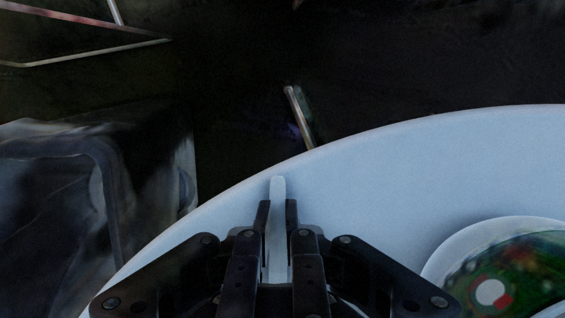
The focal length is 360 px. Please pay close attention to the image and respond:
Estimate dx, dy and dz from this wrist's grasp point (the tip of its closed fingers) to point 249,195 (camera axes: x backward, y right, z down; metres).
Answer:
(-0.004, -0.017, -0.012)

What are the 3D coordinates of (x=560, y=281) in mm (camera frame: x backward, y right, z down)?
(-142, 110, 48)

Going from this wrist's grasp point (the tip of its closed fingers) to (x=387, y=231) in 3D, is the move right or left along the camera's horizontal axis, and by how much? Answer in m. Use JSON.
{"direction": "right", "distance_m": 0.068}

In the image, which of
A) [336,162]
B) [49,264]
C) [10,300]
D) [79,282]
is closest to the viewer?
[336,162]

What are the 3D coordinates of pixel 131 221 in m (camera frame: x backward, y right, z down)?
(-0.576, -0.242, 0.100)

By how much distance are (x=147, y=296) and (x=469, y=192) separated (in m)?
0.19

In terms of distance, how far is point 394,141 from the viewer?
207 mm

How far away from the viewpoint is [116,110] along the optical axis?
89.1 centimetres

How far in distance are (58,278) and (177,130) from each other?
1.476 feet

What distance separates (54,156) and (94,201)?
1.394ft

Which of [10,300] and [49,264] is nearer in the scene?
[10,300]

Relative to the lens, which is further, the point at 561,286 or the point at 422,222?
the point at 422,222

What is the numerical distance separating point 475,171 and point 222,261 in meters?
0.16

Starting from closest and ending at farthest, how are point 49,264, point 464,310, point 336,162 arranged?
point 464,310, point 336,162, point 49,264

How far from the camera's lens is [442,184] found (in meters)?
0.22

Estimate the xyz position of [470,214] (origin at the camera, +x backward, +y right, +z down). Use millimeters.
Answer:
(-223, 116, 34)

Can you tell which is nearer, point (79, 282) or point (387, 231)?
point (387, 231)

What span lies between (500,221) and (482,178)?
3.2cm

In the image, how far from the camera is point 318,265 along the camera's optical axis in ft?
0.45

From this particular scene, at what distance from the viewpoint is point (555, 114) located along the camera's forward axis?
0.671ft

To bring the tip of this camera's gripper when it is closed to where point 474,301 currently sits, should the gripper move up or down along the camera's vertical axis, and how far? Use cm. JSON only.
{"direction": "down", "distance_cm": 3.0}

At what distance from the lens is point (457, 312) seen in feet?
0.39

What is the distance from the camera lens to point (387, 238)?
0.23 metres

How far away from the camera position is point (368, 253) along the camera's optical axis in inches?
5.95

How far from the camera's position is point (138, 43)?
3.836 ft

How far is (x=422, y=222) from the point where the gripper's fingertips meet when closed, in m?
0.09
